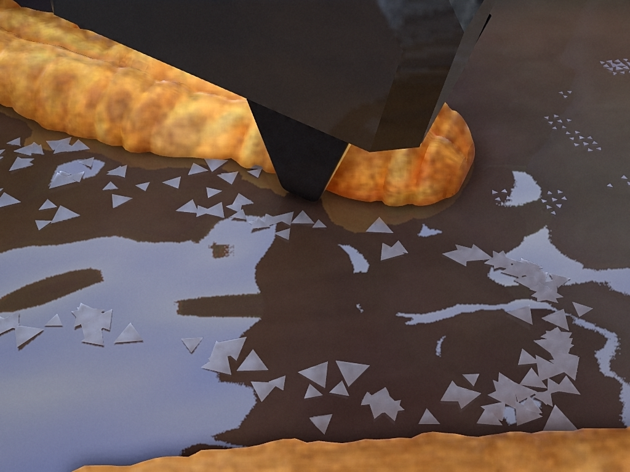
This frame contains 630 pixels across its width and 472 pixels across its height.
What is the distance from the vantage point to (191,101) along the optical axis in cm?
21.7

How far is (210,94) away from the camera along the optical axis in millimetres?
220

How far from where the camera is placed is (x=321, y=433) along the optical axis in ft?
0.474

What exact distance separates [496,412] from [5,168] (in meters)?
0.150

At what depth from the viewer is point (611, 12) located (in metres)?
0.295

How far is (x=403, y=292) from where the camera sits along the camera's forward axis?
0.570ft

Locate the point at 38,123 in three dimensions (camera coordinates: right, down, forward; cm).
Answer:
(-8.6, -3.5, 22.7)

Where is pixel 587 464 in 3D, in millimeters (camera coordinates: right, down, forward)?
(44, 37, 117)

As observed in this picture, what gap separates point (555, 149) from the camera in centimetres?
22.0

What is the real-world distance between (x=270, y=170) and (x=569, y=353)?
95 millimetres

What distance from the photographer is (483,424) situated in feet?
0.480

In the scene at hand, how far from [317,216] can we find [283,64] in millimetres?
100

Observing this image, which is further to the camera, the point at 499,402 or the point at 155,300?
the point at 155,300

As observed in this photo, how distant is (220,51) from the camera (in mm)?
99

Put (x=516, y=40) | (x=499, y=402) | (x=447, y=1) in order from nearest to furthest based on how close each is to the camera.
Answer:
(x=447, y=1), (x=499, y=402), (x=516, y=40)

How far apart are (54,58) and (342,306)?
12.5 cm

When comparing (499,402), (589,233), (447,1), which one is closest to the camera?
(447,1)

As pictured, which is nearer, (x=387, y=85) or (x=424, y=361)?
(x=387, y=85)

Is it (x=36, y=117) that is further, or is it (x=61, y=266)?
(x=36, y=117)

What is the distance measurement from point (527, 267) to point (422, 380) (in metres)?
0.045

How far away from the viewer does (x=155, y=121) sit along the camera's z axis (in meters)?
0.214

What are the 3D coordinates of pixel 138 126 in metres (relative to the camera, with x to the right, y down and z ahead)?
(-0.051, -0.032, 0.212)

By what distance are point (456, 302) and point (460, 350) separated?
0.014 m
